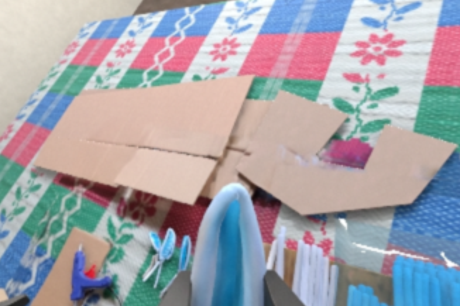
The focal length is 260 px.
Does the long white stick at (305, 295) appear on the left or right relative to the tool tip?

right

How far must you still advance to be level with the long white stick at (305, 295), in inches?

4.1

